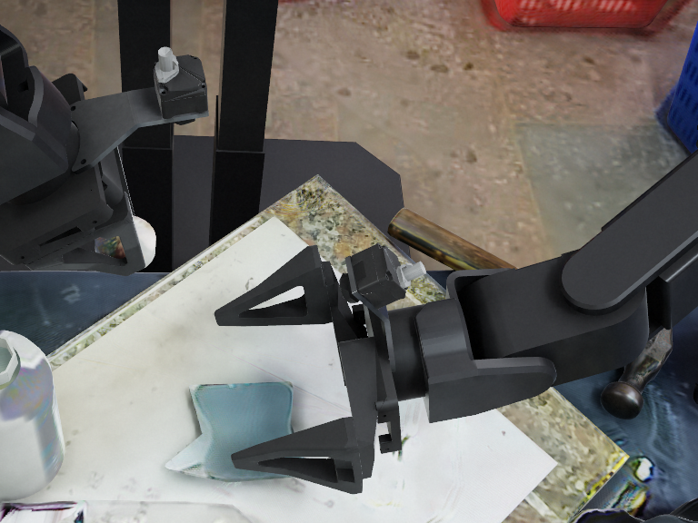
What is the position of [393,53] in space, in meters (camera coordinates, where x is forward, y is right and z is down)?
(2.091, 0.087, -0.404)

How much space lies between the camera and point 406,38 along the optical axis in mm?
2121

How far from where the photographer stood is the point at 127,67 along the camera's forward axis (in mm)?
1003

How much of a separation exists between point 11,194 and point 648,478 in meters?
0.49

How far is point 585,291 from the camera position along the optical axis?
63.3 centimetres

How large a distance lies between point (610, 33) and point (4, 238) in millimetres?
1847

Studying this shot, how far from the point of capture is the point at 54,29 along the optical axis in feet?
6.57

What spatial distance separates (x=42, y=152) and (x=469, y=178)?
144.0cm

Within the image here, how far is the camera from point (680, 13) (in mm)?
2284

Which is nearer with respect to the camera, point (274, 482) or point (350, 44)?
point (274, 482)

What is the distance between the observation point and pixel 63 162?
0.55 meters

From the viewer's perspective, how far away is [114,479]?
2.316 ft

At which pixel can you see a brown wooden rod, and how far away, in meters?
(449, 247), 0.865 meters

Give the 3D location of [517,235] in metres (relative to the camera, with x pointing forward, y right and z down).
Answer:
(1.863, 0.291, -0.045)

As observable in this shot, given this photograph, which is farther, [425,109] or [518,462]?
[425,109]

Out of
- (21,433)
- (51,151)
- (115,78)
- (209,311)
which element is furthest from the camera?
(115,78)

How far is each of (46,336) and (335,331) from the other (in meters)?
0.23

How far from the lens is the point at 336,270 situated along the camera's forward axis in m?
0.82
